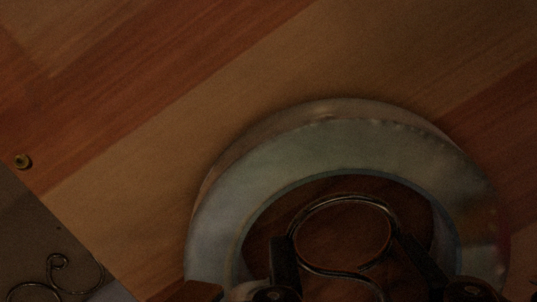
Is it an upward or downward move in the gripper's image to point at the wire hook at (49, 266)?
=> down
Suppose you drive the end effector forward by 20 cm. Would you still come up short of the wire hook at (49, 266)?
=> No
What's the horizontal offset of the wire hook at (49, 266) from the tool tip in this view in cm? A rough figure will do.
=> left: 16
